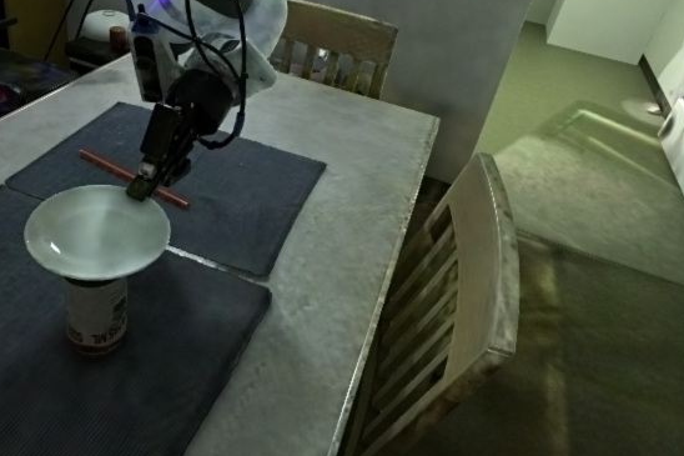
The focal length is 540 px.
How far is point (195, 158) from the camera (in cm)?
96.1
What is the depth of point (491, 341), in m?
0.541
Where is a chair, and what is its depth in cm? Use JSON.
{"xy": [481, 315], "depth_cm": 60.6}
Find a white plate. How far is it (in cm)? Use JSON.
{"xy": [102, 245], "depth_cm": 54.0}
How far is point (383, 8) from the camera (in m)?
1.993
